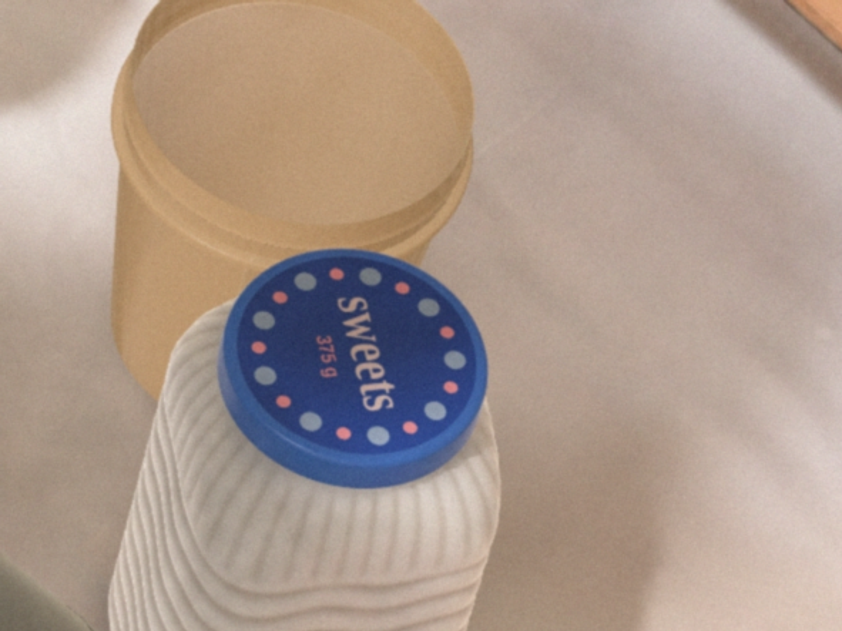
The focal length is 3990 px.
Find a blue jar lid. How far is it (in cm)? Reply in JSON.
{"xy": [341, 331], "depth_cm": 129.8}
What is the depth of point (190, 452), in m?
1.309
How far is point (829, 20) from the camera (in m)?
1.501
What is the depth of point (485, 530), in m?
1.315
